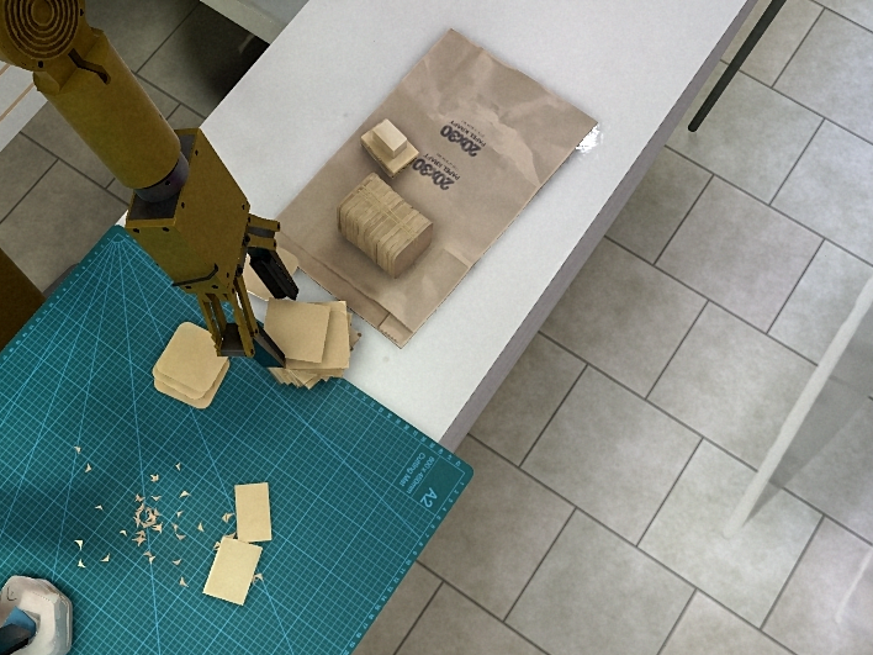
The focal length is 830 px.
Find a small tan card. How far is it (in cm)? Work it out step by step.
Location: (229, 566)
Endpoints: (222, 599), (242, 541)
Size in pixels = √((242 - 222)² + (599 - 541)²) = 61 px
True size ≈ 5.5 cm
Depth = focal length · true size / size in pixels = 830 · 5.5 / 61 = 74.8 cm
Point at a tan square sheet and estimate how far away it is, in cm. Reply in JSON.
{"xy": [302, 326], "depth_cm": 78.4}
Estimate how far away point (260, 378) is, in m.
0.82
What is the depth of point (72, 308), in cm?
84.4
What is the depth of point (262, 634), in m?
0.76
